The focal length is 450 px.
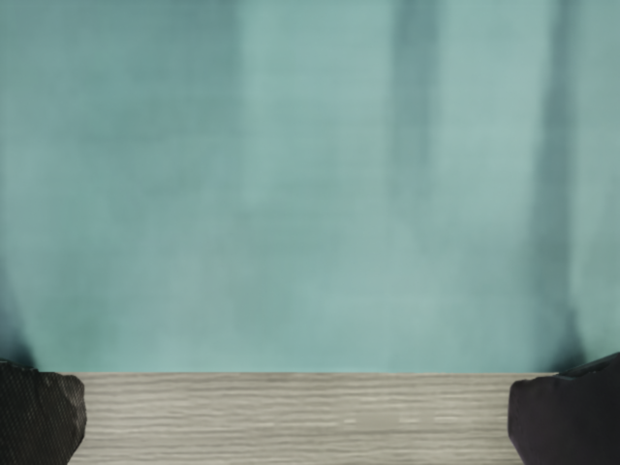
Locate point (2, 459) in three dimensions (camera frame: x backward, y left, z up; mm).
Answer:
(-72, 49, -36)

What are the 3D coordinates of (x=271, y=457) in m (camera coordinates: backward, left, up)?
(-0.131, 0.011, -0.065)

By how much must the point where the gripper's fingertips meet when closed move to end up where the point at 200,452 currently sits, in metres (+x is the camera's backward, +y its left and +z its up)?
(-0.034, 0.031, -0.033)

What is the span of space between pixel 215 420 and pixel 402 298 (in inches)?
3.05

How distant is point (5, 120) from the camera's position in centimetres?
7.0

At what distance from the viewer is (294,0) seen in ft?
0.216

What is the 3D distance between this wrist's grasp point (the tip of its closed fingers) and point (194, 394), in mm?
45

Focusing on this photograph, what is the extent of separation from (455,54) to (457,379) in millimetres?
90

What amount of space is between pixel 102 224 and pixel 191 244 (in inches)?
0.58

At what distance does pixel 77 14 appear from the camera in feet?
0.216

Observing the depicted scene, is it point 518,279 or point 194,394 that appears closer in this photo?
point 518,279

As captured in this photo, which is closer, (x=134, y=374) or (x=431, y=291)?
(x=431, y=291)

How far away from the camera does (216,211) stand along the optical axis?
0.243 feet

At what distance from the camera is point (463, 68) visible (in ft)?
0.225

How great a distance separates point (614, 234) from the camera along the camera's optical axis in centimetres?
7.6

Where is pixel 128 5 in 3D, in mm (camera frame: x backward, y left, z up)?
(-66, 26, 33)

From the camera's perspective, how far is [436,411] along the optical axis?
128mm

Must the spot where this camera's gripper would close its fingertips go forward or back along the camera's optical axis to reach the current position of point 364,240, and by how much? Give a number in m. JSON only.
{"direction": "back", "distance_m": 0.021}

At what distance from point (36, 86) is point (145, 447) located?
0.341ft

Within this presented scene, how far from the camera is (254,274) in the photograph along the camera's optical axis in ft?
0.252

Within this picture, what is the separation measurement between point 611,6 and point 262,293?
69 millimetres

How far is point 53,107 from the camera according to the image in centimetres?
6.9

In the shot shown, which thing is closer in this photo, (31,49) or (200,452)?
(31,49)

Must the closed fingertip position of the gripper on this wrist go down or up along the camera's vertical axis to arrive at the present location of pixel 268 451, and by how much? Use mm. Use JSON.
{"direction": "down", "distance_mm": 33}
